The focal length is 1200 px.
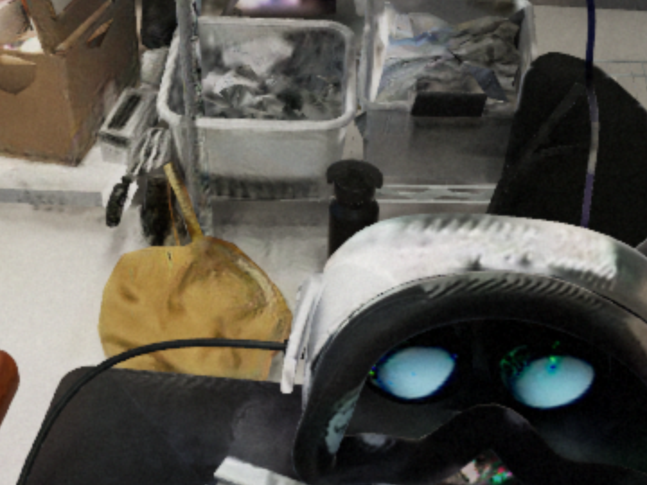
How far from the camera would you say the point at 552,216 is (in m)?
1.811

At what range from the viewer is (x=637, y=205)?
5.852 feet

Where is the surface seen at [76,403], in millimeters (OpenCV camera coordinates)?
(-146, 95, 707)

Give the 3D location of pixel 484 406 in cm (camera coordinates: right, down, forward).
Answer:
(7.8, 8.0, 57.7)

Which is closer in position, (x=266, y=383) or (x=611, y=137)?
(x=266, y=383)

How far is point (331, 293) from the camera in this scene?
1.839 ft

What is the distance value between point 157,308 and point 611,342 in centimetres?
130.4

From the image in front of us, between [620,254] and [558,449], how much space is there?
0.331ft

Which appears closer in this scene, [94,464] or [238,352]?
[94,464]

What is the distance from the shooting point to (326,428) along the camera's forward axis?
1.691ft

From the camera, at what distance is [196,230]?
6.031ft

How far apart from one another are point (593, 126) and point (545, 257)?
0.546ft

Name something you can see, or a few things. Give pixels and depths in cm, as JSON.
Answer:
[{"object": "headset", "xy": [568, 354], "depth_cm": 57.1}]

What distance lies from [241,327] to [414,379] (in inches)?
46.97

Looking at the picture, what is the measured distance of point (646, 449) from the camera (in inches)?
22.52

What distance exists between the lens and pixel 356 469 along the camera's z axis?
0.537 m

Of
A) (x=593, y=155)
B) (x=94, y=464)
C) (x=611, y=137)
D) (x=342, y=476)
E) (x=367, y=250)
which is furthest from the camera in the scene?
(x=611, y=137)

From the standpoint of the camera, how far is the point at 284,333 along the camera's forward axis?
1808 millimetres
